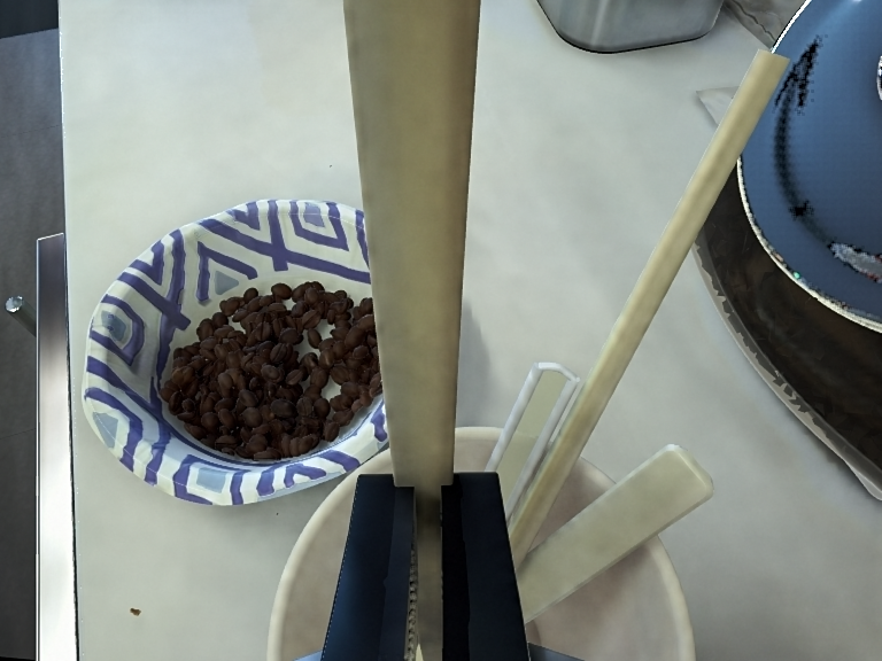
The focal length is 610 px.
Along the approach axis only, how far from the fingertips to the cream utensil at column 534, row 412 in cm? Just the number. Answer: 5.7
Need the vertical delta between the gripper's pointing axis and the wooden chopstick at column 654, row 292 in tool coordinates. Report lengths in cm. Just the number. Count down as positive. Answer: -1.6
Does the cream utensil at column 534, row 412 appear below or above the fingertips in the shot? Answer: above
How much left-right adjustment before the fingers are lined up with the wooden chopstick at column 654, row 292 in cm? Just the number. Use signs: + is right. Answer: 4.2
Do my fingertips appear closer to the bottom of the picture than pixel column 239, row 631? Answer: no
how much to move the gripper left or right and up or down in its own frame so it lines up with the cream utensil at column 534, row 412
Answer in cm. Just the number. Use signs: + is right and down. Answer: (2.3, 1.7)
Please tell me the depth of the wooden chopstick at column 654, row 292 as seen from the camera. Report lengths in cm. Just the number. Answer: 11.7
